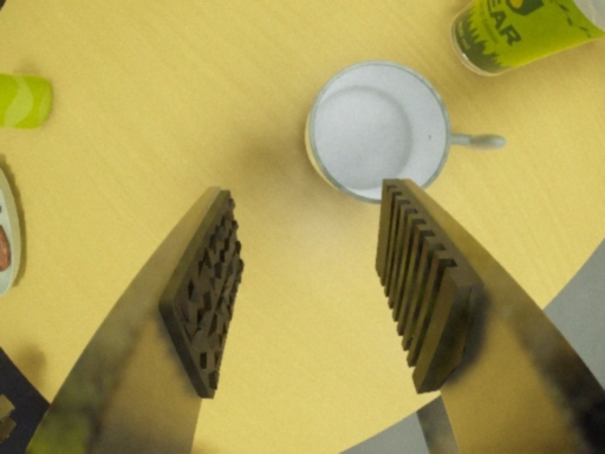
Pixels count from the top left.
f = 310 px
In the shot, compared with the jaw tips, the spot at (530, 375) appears lower.
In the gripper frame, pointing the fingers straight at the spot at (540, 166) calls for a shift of 23.9 centimeters to the right and 2.5 centimeters down.
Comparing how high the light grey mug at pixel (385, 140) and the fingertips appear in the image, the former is higher.
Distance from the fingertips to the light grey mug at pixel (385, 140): 19.1 centimeters.
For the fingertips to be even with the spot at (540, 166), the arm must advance 17.4 centimeters.
